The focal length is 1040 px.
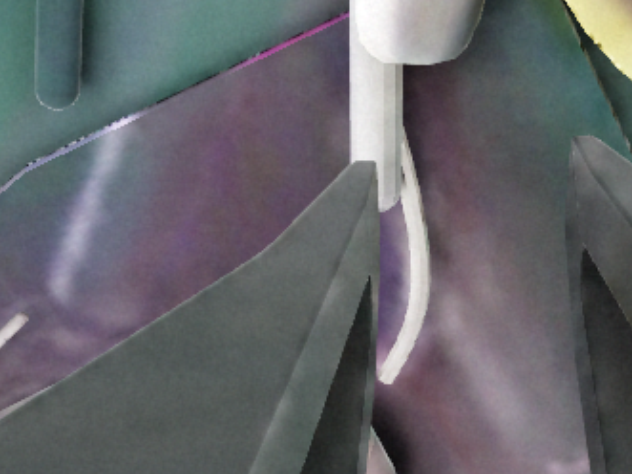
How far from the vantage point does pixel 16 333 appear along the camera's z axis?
0.636 ft

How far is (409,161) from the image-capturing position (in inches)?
6.57

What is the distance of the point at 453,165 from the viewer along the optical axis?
171 mm

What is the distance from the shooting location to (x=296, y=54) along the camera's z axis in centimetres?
16.5

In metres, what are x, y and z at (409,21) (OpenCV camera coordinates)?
(0.013, -0.030, 0.141)

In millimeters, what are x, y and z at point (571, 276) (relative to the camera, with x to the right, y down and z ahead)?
(31, 5, 123)

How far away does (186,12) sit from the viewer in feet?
0.545

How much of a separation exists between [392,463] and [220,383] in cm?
13.6

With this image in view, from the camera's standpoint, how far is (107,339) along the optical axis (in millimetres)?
193

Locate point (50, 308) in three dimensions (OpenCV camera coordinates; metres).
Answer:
(-0.046, 0.012, 0.191)

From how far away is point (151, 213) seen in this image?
180mm

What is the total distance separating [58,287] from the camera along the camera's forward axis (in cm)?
18.9

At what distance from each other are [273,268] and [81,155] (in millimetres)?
94

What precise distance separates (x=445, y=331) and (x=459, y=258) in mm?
15

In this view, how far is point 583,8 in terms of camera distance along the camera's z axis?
138 millimetres

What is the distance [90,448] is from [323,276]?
1.16 inches

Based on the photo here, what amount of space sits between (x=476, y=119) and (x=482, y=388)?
0.173 feet
